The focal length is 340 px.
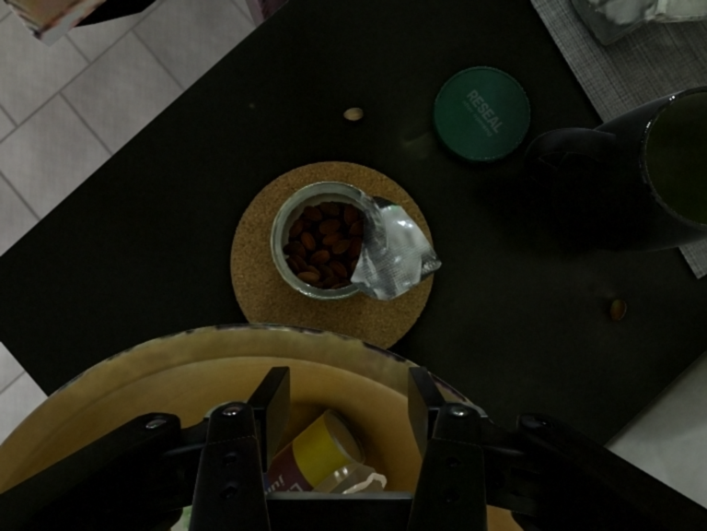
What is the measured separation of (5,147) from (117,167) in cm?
119.9

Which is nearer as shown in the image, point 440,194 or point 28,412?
point 440,194

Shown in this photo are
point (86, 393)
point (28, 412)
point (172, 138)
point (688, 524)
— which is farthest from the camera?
point (28, 412)

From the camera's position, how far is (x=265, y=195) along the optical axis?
30.3cm

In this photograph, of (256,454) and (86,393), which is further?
(86,393)

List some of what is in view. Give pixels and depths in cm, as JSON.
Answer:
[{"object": "green plastic lid", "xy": [496, 112], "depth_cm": 30.6}, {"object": "dark cup", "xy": [632, 162], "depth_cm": 20.6}, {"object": "tin", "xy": [328, 241], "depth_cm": 26.9}]

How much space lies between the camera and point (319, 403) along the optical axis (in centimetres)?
27.7

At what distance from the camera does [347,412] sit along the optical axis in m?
0.274

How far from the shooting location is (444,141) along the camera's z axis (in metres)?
0.304

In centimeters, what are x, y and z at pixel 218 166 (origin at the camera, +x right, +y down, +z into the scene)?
(-12.5, -9.2, 31.3)

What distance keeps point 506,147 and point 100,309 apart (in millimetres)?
398

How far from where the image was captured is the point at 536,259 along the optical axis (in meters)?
0.308

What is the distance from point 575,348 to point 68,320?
1.520 ft

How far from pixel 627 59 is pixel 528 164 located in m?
0.169

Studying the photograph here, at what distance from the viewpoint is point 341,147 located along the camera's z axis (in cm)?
31.3

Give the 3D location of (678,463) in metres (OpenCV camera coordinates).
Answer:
(0.247, 0.150, 0.256)

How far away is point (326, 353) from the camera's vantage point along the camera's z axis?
15.6 centimetres

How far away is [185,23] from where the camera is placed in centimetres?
107.9
